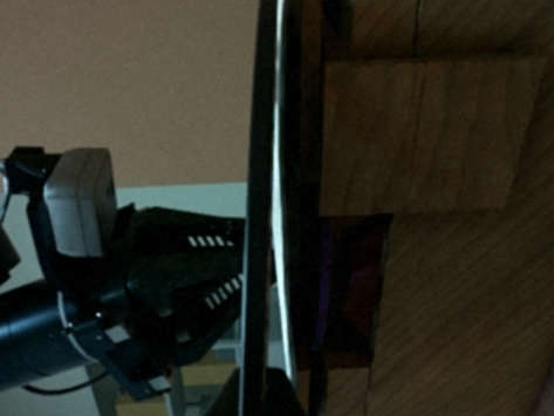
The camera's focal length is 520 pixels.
(1) So how far away from us is the record located at (x=264, y=40) in this picture?
A. 7.8 centimeters
B. 14.5 centimeters
Solution: A.
(2) What distance is the surface at (x=337, y=176) from the camera at?
A. 11.0 centimeters
B. 5.2 centimeters
Solution: A.
(3) Depth estimate for the surface at (x=80, y=204), please.
A. 22.5 centimeters
B. 15.7 centimeters
Solution: A.
(4) Measured from the camera, is the surface at (x=18, y=151) farther than the surface at (x=166, y=107)?
A. Yes
B. No
Solution: B.
(5) How far do you reckon the surface at (x=262, y=152) is from the record located at (x=264, y=40)?
A. 3.6 centimeters
B. 2.0 centimeters
Solution: B.
(6) Give me the range from the camera to the surface at (x=209, y=253).
A. 50.6 centimeters
B. 26.8 centimeters
C. 14.2 centimeters
Solution: B.
(7) What's the depth of the surface at (x=387, y=128) in this frame?
A. 30.1 centimeters
B. 17.8 centimeters
C. 10.5 centimeters
Solution: C.
